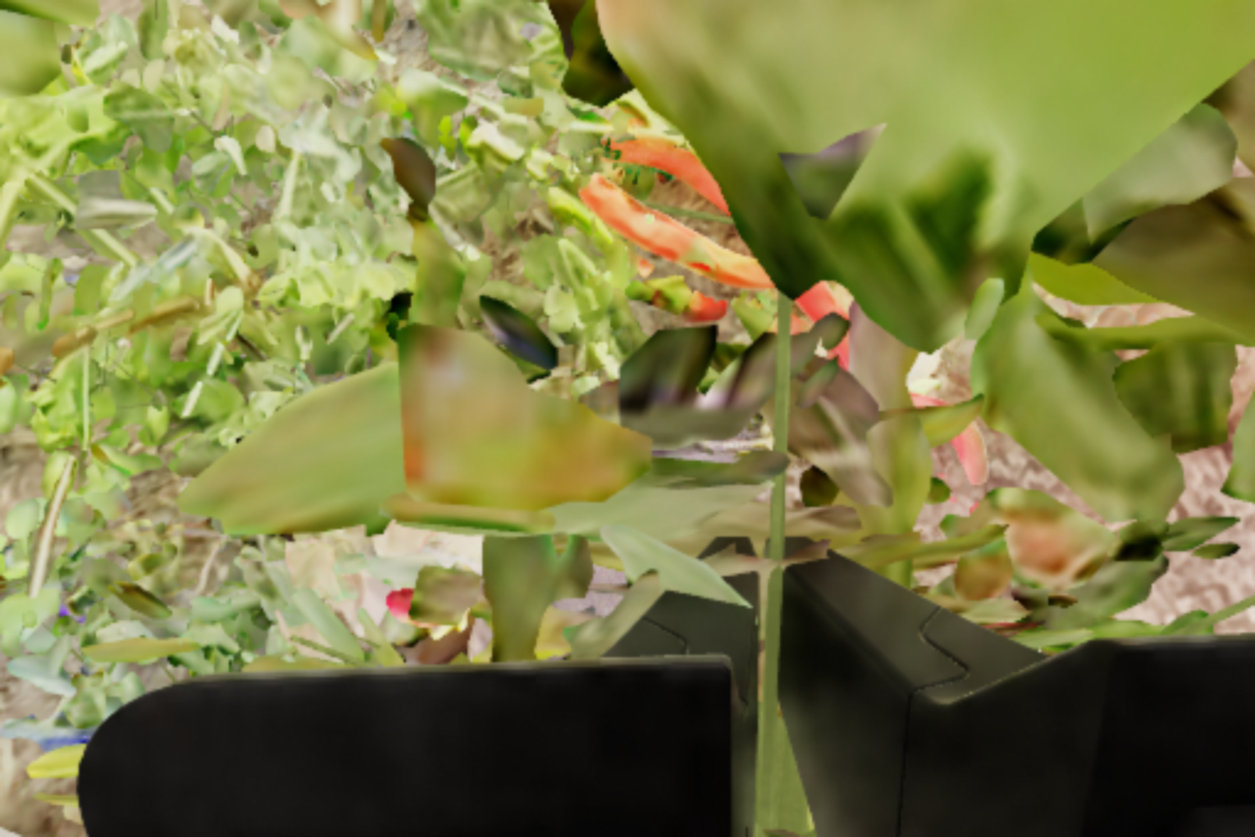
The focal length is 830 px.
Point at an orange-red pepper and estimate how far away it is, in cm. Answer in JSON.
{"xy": [673, 237], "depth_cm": 41.2}
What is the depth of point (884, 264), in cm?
6.7
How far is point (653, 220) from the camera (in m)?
0.408
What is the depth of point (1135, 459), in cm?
11.4
